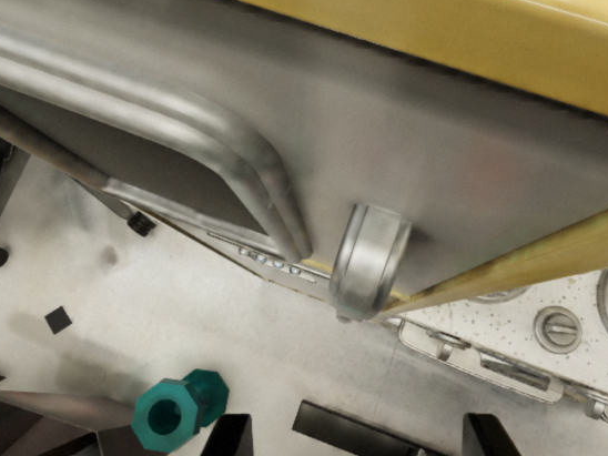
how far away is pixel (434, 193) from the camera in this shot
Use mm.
89 millimetres
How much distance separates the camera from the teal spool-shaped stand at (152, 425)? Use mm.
804 millimetres
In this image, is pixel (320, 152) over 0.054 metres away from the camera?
yep
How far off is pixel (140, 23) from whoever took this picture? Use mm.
72 millimetres
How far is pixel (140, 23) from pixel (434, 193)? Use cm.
6.6 centimetres
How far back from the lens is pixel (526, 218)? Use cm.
8.1 centimetres
